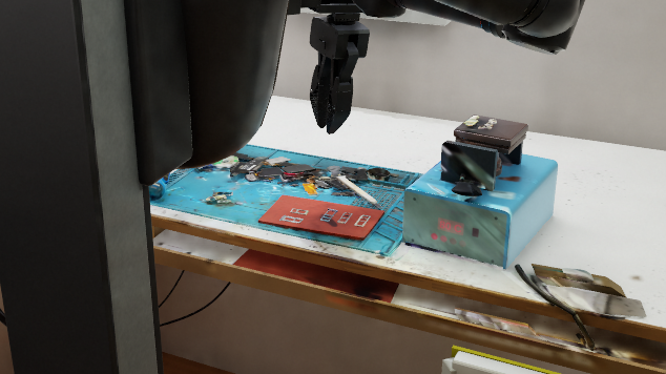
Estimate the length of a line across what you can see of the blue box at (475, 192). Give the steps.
Real span ≈ 17.6 cm
Endpoints: (439, 161), (530, 239)
Apparent span = √((530 − 439)² + (239 − 161)²) = 120 px
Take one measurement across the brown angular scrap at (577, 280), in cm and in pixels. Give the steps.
Real span ≈ 11.3 cm
Endpoints: (534, 273), (621, 288)
Apparent span = √((621 − 534)² + (288 − 273)²) = 88 px
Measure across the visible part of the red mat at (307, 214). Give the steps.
Real span ≈ 17.6 cm
Endpoints: (268, 209), (375, 225)
Apparent span = √((375 − 268)² + (225 − 209)²) = 108 px
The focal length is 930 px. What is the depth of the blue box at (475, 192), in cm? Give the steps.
Distance = focal length × real span ÷ apparent span = 930 × 17.6 ÷ 120 = 136.4 cm
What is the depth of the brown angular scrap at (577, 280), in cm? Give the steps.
Distance = focal length × real span ÷ apparent span = 930 × 11.3 ÷ 88 = 119.4 cm
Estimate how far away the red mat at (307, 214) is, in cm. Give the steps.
Distance = focal length × real span ÷ apparent span = 930 × 17.6 ÷ 108 = 151.6 cm
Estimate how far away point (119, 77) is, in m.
0.89
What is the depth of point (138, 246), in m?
0.97
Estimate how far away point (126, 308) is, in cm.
96.9
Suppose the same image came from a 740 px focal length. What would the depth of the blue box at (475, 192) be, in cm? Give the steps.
Distance = focal length × real span ÷ apparent span = 740 × 17.6 ÷ 120 = 108.5 cm
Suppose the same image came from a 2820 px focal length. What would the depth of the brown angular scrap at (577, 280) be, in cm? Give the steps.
Distance = focal length × real span ÷ apparent span = 2820 × 11.3 ÷ 88 = 362.1 cm
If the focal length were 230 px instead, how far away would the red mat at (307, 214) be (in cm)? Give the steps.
Distance = focal length × real span ÷ apparent span = 230 × 17.6 ÷ 108 = 37.5 cm
